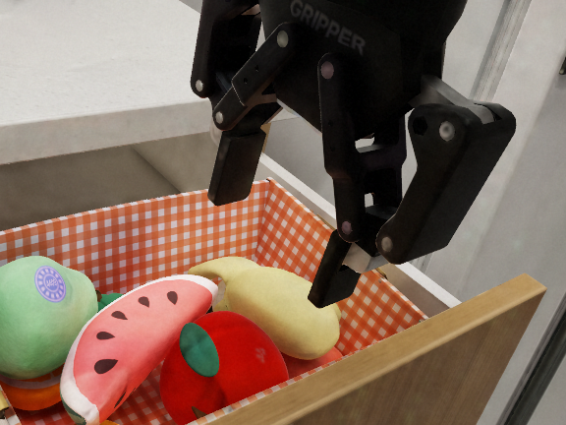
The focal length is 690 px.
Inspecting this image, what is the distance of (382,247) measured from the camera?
242 millimetres

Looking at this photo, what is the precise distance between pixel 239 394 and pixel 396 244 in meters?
0.200

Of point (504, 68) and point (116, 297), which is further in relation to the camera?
point (504, 68)

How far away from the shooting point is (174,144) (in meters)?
0.694

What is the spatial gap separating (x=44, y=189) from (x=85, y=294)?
0.268 meters

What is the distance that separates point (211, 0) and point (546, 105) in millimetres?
339

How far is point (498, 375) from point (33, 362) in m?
0.319

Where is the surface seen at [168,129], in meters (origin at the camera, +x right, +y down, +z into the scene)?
(-0.085, -0.062, 0.508)

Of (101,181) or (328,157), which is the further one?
(101,181)

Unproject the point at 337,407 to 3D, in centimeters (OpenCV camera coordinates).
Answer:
(2.7, 9.7, 34.4)

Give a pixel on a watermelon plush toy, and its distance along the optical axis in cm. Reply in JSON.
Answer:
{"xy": [127, 350], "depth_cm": 39.8}

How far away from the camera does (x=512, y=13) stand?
53.4cm

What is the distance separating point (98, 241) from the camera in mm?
464

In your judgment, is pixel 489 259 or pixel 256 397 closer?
pixel 256 397

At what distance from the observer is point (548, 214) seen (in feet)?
2.165

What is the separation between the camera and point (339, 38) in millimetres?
240

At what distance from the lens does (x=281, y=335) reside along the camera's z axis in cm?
44.3

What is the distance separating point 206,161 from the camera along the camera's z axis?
657 millimetres
